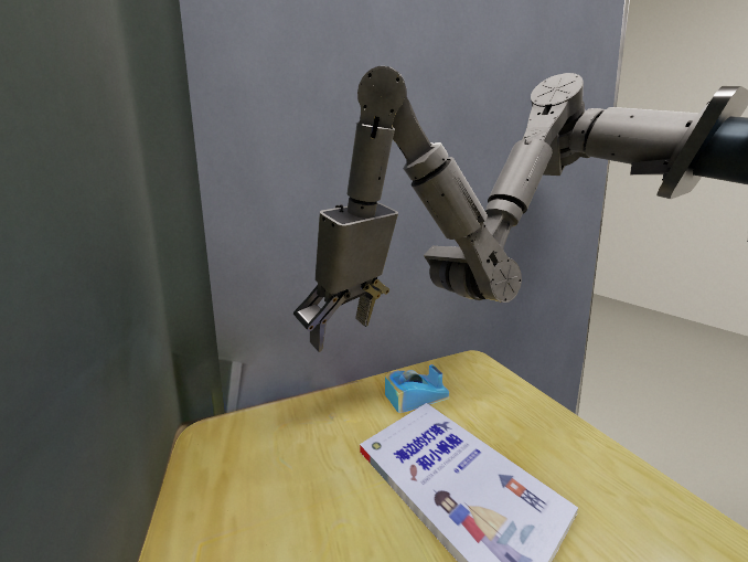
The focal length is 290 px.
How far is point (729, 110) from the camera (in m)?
0.373
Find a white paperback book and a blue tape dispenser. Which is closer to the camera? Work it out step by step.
White paperback book: at (427, 476), depth ≈ 36.0 cm
Blue tape dispenser: at (435, 386), depth ≈ 51.2 cm
Compare the depths: 36.0 < 51.2
Answer: white paperback book
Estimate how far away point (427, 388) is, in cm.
49.5
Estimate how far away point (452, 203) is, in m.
0.335
